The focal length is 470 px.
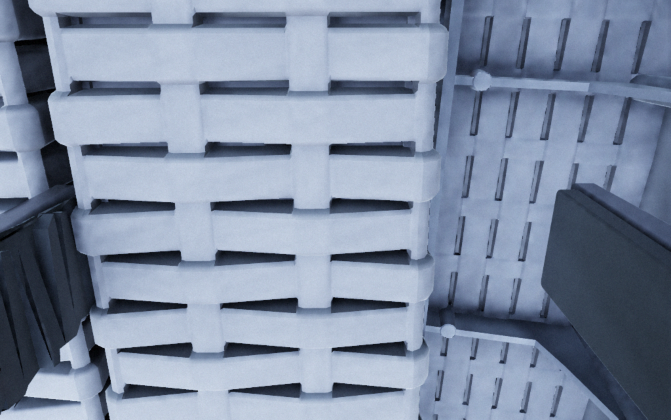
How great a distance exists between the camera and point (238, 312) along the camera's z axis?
0.262ft

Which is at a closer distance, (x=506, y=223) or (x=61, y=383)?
(x=61, y=383)

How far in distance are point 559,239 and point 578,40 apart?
0.217ft

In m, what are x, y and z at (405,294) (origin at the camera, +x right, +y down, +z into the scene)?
(0.011, 0.014, 0.077)

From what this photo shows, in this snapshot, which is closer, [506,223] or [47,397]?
[47,397]

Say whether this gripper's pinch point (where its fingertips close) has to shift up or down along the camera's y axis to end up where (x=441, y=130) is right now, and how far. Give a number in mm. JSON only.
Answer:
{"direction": "up", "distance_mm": 24}

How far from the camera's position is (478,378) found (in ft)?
0.508

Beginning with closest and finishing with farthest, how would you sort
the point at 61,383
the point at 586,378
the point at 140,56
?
the point at 140,56, the point at 61,383, the point at 586,378

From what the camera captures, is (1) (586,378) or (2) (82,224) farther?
(1) (586,378)

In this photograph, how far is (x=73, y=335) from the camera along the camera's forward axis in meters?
0.074

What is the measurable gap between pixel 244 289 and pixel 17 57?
0.176ft

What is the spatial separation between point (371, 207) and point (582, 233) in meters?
0.032

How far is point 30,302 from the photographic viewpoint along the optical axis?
0.212ft

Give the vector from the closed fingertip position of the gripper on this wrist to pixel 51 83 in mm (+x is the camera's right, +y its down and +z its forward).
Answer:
(-50, -28, 2)

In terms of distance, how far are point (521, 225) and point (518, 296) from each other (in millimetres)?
24

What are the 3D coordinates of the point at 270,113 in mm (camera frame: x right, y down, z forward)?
(-9, -14, 67)

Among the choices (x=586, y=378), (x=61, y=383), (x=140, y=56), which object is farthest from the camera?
(x=586, y=378)

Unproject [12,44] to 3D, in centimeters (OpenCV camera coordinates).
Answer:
(-5.3, -2.7, 7.6)

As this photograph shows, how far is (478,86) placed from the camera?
117 mm

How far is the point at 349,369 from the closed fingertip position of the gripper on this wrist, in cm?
2.4

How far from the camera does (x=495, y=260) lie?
141 mm

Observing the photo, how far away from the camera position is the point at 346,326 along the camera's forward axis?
0.080 metres

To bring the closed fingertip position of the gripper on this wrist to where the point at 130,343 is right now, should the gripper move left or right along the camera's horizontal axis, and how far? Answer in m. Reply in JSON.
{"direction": "left", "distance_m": 0.034}

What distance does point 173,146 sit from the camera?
69mm

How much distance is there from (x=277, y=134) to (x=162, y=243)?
26 millimetres

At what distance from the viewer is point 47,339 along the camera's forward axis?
6.6 cm
